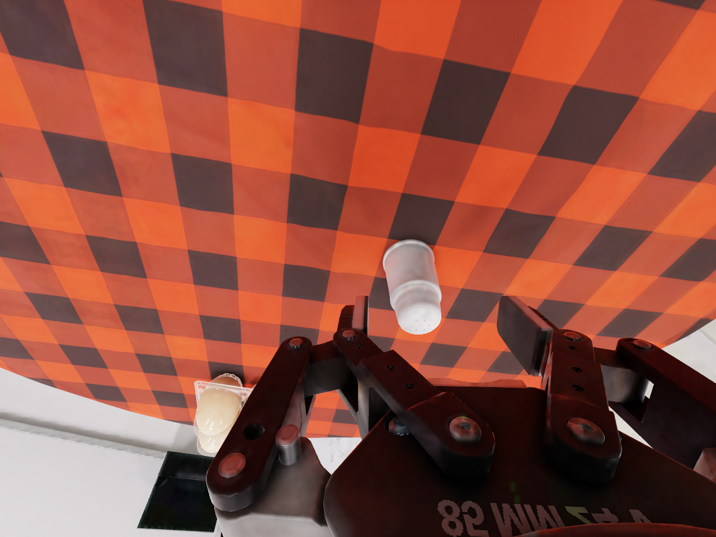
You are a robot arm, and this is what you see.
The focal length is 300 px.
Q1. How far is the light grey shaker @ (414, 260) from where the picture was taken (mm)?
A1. 222 millimeters

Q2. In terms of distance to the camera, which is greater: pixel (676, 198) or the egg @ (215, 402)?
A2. the egg @ (215, 402)

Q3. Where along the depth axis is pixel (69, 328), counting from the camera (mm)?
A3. 318 millimeters

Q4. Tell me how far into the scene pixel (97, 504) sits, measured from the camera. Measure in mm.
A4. 820 millimeters

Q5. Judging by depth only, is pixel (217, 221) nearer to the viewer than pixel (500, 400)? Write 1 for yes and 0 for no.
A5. 0

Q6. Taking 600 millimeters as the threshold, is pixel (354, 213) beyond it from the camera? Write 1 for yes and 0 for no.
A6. 0

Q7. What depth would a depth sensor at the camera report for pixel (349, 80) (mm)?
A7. 175 millimeters

